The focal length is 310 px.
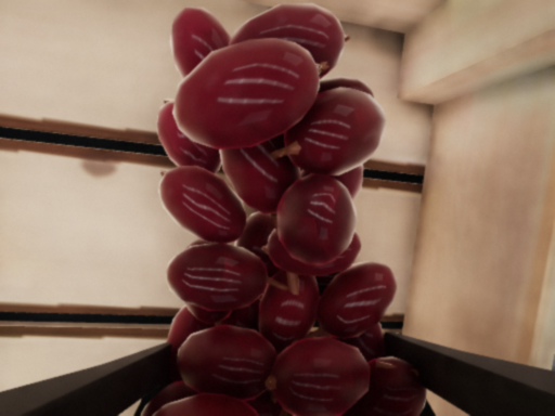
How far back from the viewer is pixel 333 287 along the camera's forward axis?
0.299 ft

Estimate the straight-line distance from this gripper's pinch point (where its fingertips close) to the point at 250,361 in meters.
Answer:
0.037

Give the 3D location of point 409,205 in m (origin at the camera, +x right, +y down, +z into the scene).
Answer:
(0.061, -0.001, 0.146)

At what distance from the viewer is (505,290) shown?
0.100m

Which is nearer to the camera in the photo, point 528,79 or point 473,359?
point 473,359

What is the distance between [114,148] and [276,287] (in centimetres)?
8.8

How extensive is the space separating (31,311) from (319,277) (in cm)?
11.4

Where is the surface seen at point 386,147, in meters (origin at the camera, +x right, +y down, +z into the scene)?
(0.049, -0.027, 0.141)

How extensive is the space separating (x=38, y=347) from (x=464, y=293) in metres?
0.168

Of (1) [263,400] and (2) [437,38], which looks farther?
(2) [437,38]

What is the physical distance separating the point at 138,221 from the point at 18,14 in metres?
0.085

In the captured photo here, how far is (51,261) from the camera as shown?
123mm

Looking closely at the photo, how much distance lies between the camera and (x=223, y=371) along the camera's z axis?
7.2cm

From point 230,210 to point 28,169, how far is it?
91 millimetres

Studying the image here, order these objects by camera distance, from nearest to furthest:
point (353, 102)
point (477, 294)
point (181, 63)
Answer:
1. point (353, 102)
2. point (181, 63)
3. point (477, 294)

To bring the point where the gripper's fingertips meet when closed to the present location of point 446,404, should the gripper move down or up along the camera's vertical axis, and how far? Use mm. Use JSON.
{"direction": "down", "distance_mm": 26}

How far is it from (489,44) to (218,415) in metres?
0.119

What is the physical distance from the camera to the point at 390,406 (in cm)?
7.7

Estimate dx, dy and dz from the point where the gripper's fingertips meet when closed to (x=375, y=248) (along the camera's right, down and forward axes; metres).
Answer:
(0.044, -0.031, 0.039)

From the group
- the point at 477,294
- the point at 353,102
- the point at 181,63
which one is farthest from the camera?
the point at 477,294

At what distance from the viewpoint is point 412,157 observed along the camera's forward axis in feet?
0.471

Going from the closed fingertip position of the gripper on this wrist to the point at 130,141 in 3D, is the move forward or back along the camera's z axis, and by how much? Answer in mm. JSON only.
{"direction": "forward", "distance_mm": 19}

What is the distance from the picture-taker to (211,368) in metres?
0.072

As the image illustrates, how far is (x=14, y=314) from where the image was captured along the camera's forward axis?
4.99 inches

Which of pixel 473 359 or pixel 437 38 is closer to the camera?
pixel 473 359

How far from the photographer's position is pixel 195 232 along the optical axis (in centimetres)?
8.4

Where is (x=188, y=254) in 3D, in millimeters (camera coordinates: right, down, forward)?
(-22, 11, 77)
